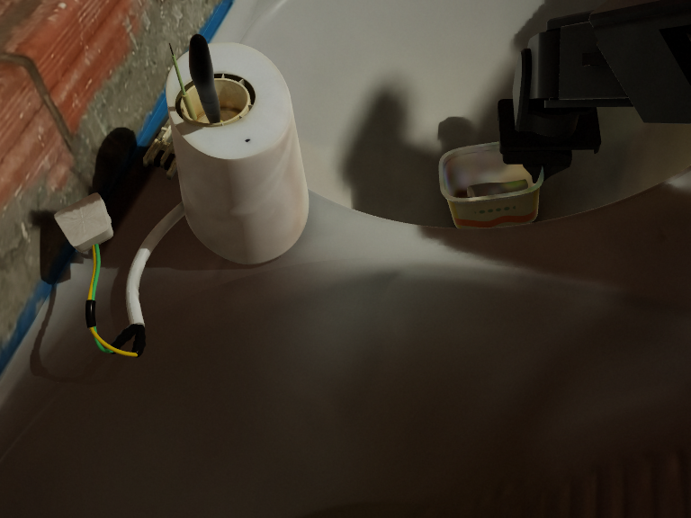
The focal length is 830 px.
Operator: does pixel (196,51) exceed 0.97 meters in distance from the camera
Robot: No
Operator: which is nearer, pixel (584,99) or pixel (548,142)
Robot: Pixel (584,99)
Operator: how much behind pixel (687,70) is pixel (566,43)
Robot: 0.156 meters
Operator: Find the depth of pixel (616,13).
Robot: 0.560 meters
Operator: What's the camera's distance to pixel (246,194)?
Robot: 0.607 meters
